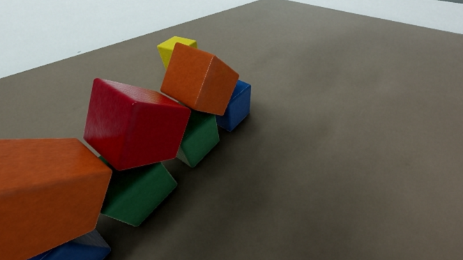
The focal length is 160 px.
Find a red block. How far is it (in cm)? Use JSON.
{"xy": [123, 120], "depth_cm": 10.0}
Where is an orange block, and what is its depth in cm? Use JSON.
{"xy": [190, 86], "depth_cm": 14.1}
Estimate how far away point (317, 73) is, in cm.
31.8
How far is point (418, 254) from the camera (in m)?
0.137
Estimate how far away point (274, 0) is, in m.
0.680
